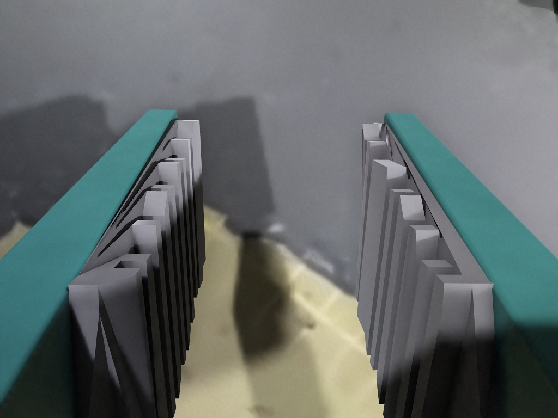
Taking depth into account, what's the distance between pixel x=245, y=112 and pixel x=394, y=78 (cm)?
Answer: 3.2 cm.
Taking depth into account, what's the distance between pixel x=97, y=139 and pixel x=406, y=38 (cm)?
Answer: 6.8 cm.
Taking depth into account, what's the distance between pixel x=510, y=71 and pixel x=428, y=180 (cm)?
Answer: 7.2 cm.
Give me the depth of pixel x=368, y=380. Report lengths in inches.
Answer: 4.9 in.
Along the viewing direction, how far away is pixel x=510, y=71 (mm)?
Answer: 114 mm.
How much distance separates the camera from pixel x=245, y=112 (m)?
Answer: 0.115 m.
